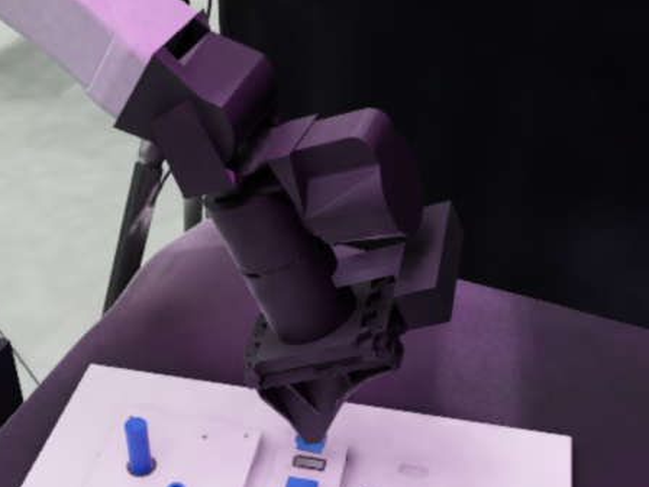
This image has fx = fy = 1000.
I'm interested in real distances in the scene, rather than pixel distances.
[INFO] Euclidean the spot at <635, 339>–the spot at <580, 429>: 12 centimetres.
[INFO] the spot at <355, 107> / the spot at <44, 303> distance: 79 centimetres.
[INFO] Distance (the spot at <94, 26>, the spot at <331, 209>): 16 centimetres.
